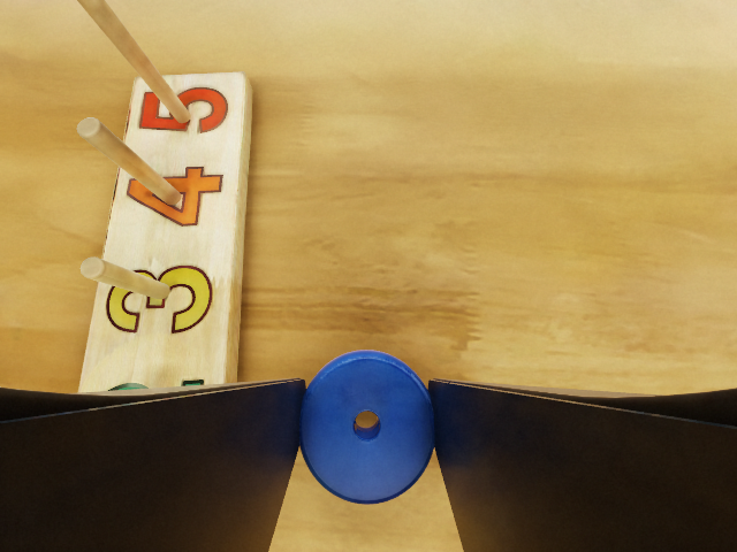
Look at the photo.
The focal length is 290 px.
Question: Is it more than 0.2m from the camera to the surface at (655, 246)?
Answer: no

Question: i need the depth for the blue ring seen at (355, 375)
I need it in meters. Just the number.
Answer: 0.081

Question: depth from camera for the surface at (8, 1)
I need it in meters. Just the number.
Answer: 0.170

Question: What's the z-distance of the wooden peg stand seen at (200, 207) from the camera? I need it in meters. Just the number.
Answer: 0.124

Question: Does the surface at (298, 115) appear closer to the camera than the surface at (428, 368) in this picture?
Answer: no

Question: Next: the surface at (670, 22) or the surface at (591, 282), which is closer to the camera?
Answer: surface at (591, 282)

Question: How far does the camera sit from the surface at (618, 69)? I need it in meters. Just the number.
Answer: 0.154

